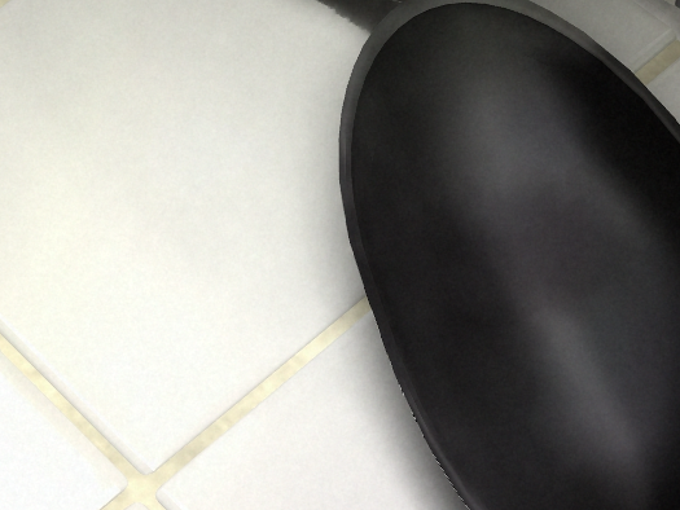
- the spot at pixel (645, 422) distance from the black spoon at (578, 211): 1.6 inches
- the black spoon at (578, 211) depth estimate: 14.2 inches
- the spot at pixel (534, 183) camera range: 14.3 inches
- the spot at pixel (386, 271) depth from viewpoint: 13.9 inches
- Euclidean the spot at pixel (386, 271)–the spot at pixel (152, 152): 2.7 inches
